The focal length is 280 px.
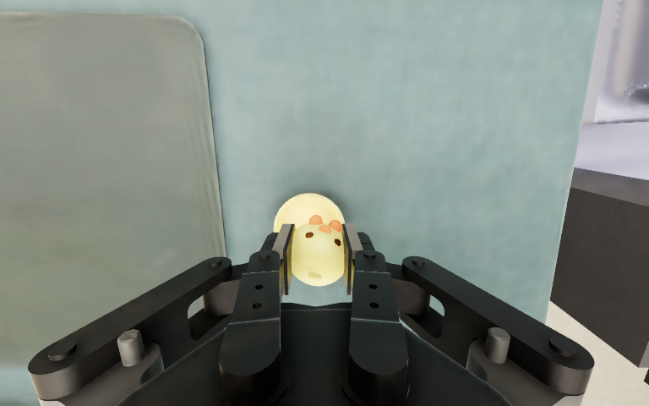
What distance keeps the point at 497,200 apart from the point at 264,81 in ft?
0.587

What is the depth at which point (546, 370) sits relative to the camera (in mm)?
66

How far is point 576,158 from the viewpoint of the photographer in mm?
557

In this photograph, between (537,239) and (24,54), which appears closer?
(24,54)

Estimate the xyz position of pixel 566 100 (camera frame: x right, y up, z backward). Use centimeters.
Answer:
(15.8, 6.7, -18.4)

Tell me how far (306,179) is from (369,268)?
0.101 m

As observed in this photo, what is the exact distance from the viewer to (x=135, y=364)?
72 millimetres

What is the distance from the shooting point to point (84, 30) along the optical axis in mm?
162

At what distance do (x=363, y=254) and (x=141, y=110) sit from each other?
0.163 metres

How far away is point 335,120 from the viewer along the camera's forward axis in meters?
0.183

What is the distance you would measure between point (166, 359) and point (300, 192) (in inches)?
4.99

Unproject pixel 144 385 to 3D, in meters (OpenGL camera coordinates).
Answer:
(-0.038, -0.039, -0.060)

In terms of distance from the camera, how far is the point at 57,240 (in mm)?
197

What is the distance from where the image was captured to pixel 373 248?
0.438ft

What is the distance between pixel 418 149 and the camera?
0.190m

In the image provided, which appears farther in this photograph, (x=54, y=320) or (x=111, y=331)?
(x=54, y=320)

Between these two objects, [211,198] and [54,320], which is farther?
[54,320]

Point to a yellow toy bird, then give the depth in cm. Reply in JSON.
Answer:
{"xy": [310, 241], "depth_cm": 13.8}
